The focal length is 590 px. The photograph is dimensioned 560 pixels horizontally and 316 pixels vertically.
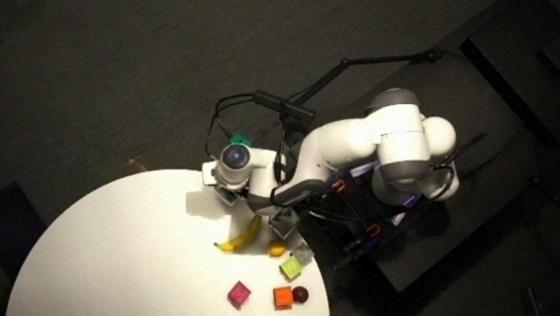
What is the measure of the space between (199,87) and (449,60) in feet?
4.038

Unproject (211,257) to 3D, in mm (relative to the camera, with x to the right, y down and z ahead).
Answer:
(-221, 318, 1907)

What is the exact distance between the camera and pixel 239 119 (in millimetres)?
2835

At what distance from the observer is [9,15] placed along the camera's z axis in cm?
289.0

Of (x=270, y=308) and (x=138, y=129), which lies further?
(x=138, y=129)

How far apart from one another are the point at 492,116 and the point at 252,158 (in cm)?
102.9

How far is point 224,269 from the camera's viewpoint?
189.9 centimetres

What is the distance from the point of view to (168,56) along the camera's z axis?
2897mm

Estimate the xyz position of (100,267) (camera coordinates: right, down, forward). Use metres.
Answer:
(-0.566, 0.346, 1.869)

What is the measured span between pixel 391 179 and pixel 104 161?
176.9cm

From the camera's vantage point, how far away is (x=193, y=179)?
197.2cm

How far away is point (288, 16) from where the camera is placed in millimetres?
3016

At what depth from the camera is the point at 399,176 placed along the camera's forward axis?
128.0 cm

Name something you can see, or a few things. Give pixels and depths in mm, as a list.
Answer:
- lime green block (290,266): 1867 mm
- magenta block (239,294): 1833 mm
- yellow banana (255,222): 1916 mm

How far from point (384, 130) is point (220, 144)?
5.168ft

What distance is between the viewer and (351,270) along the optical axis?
8.766ft

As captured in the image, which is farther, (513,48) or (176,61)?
(176,61)

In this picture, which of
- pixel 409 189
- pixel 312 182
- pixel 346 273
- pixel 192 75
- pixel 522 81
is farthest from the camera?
pixel 192 75
